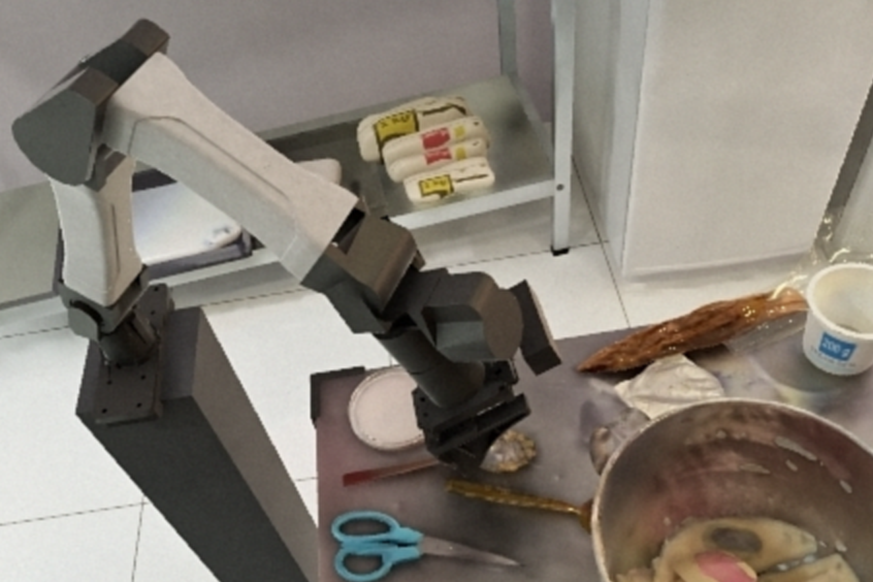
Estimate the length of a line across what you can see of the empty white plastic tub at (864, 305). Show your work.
Actual span ≈ 11.0 cm
Edges: (860, 263), (860, 371)
Span in the image = 371 − 263 = 108 px
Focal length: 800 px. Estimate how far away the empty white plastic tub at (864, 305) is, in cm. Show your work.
Distance from the camera = focal length × actual span / span in the image = 800 × 11.0 / 108 = 81.5 cm
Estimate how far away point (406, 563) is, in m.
0.762
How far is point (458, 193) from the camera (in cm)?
198.5
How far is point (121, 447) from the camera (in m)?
0.989
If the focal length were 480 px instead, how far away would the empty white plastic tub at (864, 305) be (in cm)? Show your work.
Distance from the camera = focal length × actual span / span in the image = 480 × 11.0 / 108 = 48.9 cm
